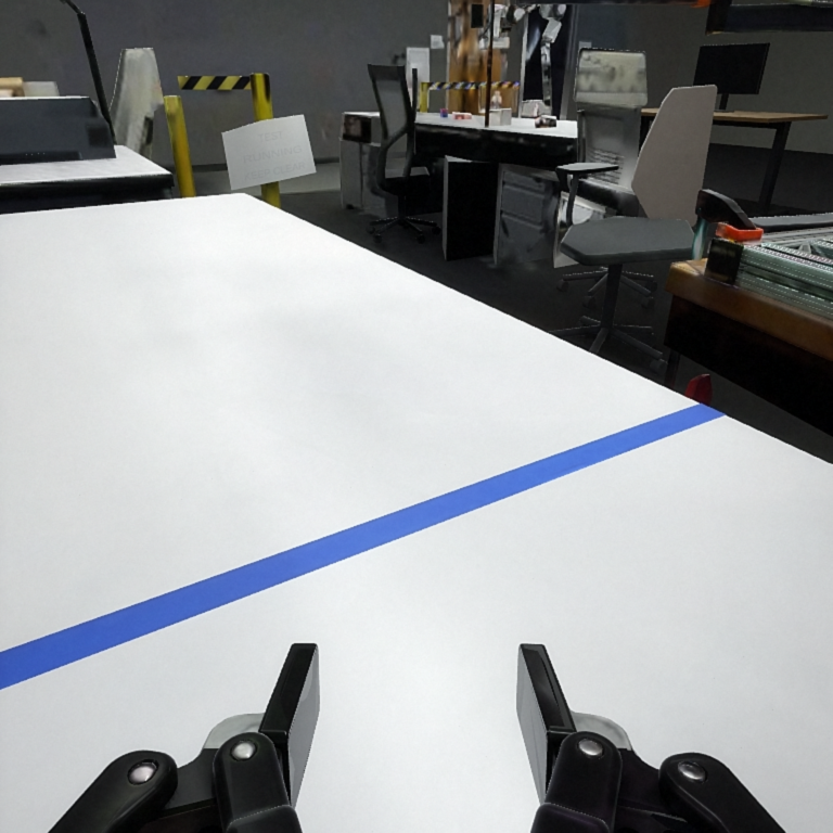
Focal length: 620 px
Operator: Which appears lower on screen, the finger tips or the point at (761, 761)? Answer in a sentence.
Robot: The point at (761, 761) is lower in the image.
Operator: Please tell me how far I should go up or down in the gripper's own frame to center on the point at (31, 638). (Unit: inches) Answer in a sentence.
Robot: Go 2.3 inches down.
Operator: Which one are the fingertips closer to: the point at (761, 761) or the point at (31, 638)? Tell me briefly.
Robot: the point at (761, 761)
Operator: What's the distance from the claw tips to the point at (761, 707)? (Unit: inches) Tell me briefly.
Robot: Something like 7.1 inches.
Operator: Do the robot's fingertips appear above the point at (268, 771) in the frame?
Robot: Yes.
